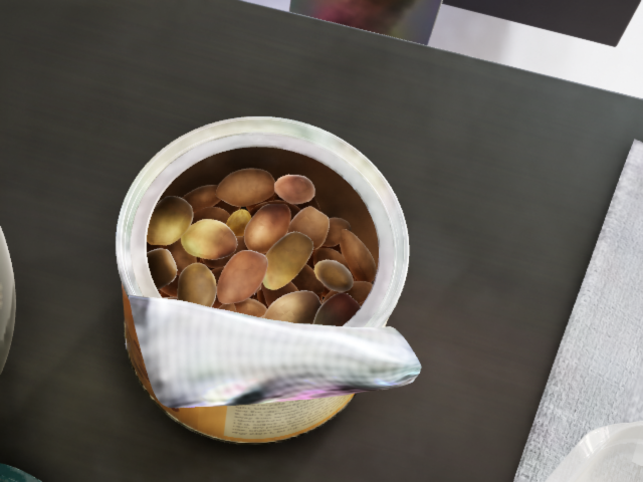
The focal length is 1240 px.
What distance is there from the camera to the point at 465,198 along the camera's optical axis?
44.7cm

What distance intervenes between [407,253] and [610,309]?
0.10 meters

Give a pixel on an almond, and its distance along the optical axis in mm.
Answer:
[298,185], 381 mm

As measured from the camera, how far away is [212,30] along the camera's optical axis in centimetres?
46.9

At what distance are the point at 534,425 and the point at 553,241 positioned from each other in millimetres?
71

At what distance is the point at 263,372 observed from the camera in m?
0.33

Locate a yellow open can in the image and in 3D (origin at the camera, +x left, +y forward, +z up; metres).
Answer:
(208,366), at (0.030, 0.327, -0.033)

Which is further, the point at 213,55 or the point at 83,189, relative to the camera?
the point at 213,55

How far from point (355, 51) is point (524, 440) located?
162mm

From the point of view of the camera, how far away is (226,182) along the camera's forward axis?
1.291ft

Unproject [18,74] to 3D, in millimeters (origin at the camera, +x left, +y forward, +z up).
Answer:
(110, 449, 60)

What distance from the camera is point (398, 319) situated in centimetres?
42.2

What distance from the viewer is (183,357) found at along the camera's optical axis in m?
0.33

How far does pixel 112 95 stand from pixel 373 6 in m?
0.31

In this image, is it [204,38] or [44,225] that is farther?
[204,38]

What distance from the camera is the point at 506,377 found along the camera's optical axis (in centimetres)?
41.6

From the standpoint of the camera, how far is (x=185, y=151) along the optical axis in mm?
374

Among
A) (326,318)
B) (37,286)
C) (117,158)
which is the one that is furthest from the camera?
(117,158)

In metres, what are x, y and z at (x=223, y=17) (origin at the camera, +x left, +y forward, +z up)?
(0.037, 0.472, 0.085)
